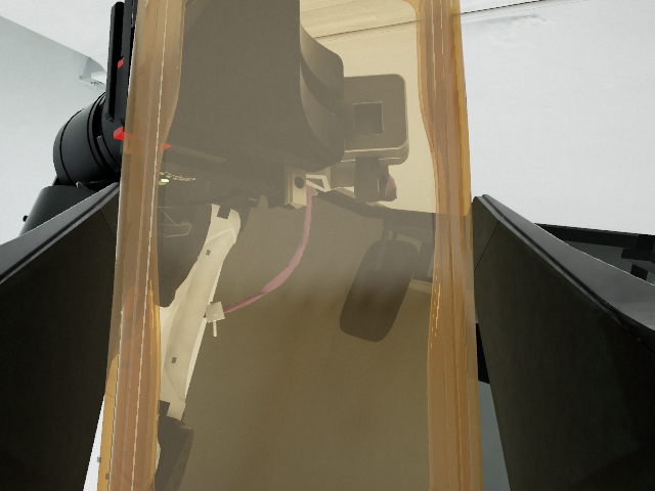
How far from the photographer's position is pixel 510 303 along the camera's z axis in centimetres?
11.7

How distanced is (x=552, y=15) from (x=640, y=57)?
0.072 metres

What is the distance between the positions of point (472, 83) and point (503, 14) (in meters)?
0.126

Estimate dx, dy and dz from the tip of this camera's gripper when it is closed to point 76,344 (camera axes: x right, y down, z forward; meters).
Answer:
(-0.037, 0.031, -0.025)

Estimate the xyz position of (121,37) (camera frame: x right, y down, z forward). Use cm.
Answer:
(-8.0, -8.1, 25.8)

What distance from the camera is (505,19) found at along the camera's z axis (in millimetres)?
426

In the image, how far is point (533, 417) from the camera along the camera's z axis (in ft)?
0.354

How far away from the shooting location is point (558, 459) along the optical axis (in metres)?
0.099

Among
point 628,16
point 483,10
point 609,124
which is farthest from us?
point 609,124

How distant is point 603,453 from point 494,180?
0.790 meters

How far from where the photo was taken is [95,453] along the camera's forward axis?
18.01 inches

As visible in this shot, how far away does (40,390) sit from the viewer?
0.330 feet

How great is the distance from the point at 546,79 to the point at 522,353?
1.426ft

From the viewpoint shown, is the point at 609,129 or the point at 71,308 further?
the point at 609,129

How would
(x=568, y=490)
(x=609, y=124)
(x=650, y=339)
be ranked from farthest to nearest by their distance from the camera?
1. (x=609, y=124)
2. (x=568, y=490)
3. (x=650, y=339)

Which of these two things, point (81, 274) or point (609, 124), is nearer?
point (81, 274)

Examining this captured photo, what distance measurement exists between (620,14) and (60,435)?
1.269ft

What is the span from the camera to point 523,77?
1.664 ft

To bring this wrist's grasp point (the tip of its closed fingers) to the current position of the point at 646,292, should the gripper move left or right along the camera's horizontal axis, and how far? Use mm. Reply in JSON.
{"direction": "right", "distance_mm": 48}

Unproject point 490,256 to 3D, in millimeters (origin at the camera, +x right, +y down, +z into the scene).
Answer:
(31, 2, 127)

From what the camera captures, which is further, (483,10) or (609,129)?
(609,129)

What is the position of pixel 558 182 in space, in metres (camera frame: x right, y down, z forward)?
(0.271, -0.074, 0.777)

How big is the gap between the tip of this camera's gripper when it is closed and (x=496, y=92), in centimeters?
45.3

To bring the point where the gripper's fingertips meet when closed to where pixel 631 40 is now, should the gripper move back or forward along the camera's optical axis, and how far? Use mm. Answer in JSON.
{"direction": "forward", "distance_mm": 272}

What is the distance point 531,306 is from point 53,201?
25.7 centimetres

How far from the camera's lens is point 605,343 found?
0.270 ft

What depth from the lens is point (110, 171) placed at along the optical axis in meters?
0.316
